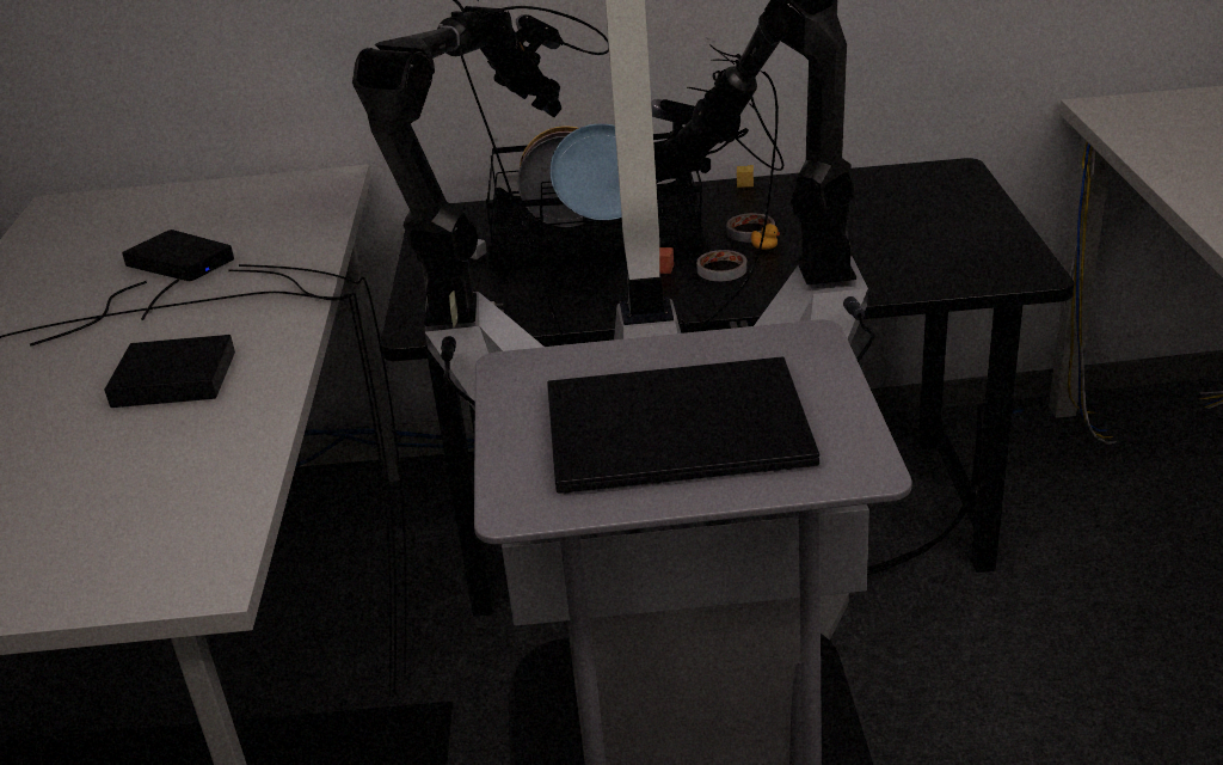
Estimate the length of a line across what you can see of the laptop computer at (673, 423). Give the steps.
Physical span ≈ 31.6 cm
Opposite edges: (551, 437), (803, 410)
Span in pixels = √((803 − 551)² + (437 − 410)²) = 253 px
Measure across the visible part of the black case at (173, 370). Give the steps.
Physical span ≈ 16.9 cm
Opposite edges: (112, 376), (229, 366)
Span in pixels = √((229 − 112)² + (376 − 366)²) = 117 px
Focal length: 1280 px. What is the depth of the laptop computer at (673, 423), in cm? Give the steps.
Depth = focal length × physical span ÷ span in pixels = 1280 × 31.6 ÷ 253 = 159.9 cm
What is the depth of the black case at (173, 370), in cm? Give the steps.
Depth = focal length × physical span ÷ span in pixels = 1280 × 16.9 ÷ 117 = 184.9 cm
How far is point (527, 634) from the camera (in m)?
2.535
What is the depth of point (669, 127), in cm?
270.2
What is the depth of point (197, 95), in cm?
261.7
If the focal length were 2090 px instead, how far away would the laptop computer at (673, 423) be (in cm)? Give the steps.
Depth = focal length × physical span ÷ span in pixels = 2090 × 31.6 ÷ 253 = 261.0 cm
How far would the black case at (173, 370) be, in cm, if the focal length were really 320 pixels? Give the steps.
Depth = focal length × physical span ÷ span in pixels = 320 × 16.9 ÷ 117 = 46.2 cm
